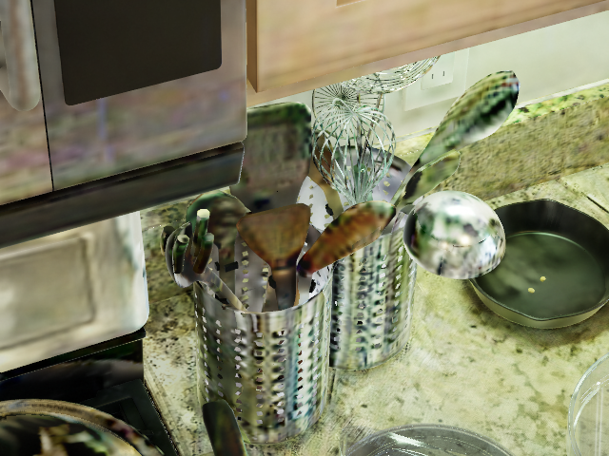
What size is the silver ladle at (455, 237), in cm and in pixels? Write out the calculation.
Physical span: about 8.2 cm
Opposite edges: (424, 197), (483, 274)
Apparent span = sqrt((483 - 424)^2 + (274 - 197)^2) = 97 px
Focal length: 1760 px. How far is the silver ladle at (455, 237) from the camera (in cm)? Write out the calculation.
Depth = focal length * physical span / apparent span = 1760 * 8.2 / 97 = 148.8 cm
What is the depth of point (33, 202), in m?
1.042
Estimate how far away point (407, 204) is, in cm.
154.0
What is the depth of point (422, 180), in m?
1.532
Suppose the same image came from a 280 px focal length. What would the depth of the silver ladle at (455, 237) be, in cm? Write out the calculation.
Depth = focal length * physical span / apparent span = 280 * 8.2 / 97 = 23.7 cm
